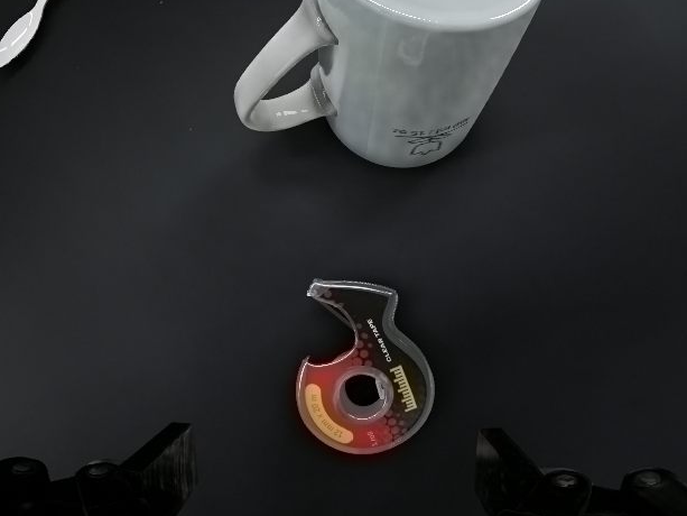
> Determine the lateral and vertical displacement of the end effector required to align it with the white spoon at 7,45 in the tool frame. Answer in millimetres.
Left: 242 millimeters, up: 215 millimeters
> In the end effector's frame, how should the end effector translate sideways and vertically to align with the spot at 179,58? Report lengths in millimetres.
Left: 95 millimeters, up: 179 millimeters
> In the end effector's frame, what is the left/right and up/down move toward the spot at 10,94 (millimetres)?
Left: 233 millimeters, up: 176 millimeters
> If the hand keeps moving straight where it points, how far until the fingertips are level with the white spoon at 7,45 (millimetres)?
90 millimeters
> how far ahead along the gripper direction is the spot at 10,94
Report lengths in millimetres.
97 millimeters
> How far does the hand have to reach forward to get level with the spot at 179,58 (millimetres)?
94 millimeters
